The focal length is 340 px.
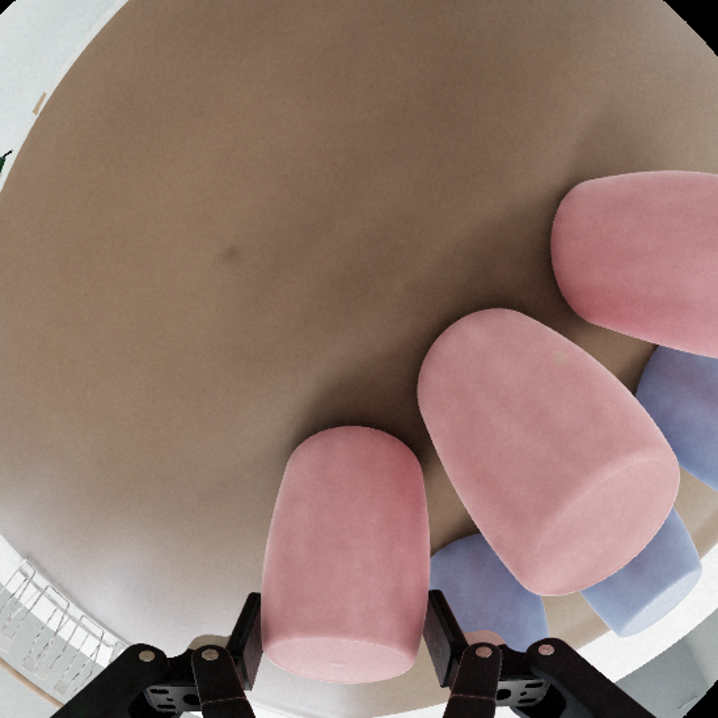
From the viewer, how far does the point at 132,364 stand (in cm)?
16.3

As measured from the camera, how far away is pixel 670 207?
68mm

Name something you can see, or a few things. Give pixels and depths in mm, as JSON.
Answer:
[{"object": "pink cup", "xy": [321, 543], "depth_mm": 102}, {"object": "white cup rack", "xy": [121, 638], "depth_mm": 299}]

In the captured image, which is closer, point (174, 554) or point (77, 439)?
point (77, 439)

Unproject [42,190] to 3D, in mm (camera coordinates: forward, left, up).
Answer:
(129, 201, 112)

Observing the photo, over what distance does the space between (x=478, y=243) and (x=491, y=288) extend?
22 millimetres

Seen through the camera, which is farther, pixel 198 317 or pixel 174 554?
pixel 174 554

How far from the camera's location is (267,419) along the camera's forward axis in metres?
0.171

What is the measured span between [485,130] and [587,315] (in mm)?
99

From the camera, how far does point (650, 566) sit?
0.088 metres

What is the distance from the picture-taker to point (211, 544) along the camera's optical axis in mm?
205

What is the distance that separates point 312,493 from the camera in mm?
126

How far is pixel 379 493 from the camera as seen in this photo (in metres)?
0.125

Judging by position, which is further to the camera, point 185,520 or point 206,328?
point 185,520

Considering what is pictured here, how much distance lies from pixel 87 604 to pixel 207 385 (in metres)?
0.477

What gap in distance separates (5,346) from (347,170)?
284 millimetres

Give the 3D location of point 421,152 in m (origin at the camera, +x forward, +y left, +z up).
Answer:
(0.131, -0.029, 0.092)

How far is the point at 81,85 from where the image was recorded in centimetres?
10.8
